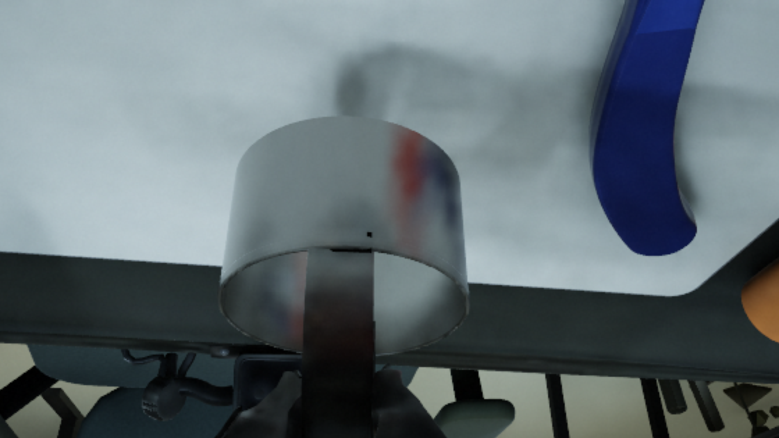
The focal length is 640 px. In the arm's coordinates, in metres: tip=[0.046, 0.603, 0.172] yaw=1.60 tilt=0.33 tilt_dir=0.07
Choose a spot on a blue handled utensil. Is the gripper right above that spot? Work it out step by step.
Blue handled utensil: pixel (641, 150)
Spot straight below the gripper: (351, 18)
Error right in the picture ≈ 0.089 m
Error up in the picture ≈ -0.041 m
Picture right, in the arm's axes = (cos(yaw), sin(yaw)) = (cos(1.60), sin(1.60)) = (-0.029, 1.000)
Picture up, in the arm's axes = (-sin(yaw), cos(yaw)) = (-1.000, -0.029)
Move = error right · picture right + error up · picture up = 0.089 · (-0.029, 1.000) + (-0.041) · (-1.000, -0.029) = (0.038, 0.090) m
Target = tip + move = (0.046, 0.603) + (0.038, 0.090) = (0.084, 0.693) m
Length of the move = √(0.038² + 0.090²) = 0.098 m
Lined up (within 0.02 m)? 0.098 ≥ 0.02, so no
